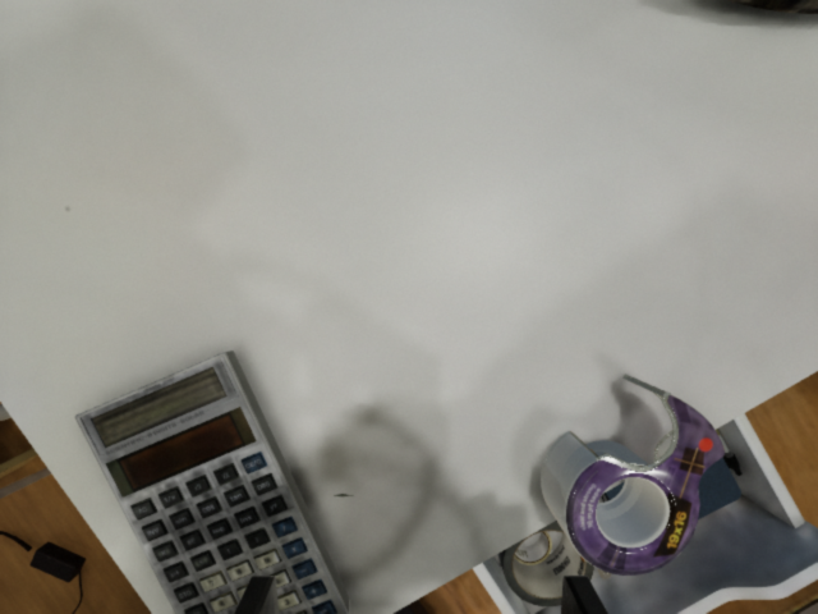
Find the offset of pixel (x=191, y=68) from the fingertip point, expressed in the gripper frame. Report lengths in cm. Round it. Tell me briefly.
=> Looks like 9cm to the left, 19cm up and 5cm forward.
How much up-down offset separates the grey calculator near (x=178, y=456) from the TCP's approach line in the tool frame, in cm? Round it. Tell me briefly.
=> Approximately 2cm up.
In the approach direction, what's the distance between the fingertips and the grey calculator, in cm? Round it. Tell me briefly.
=> Looks like 3cm.
What planar move lines the claw up with the tape near (x=658, y=509), no forward motion, in cm? Round it. Tell me briefly.
=> Approximately 10cm to the right and 1cm up.
In gripper coordinates, how is pixel (x=482, y=95) offset from the fingertips, in cm? Round it. Answer in a sentence.
=> The fingertips need to go 3cm to the right, 18cm up and 5cm forward.
The distance from the gripper fingertips to pixel (x=799, y=308) is what, in cm? Round it. Tell me briefly.
=> About 20cm.
teleop check: sideways distance from claw to the grey calculator, in cm? Round it. Tell me briefly.
=> Estimate: 10cm to the left.
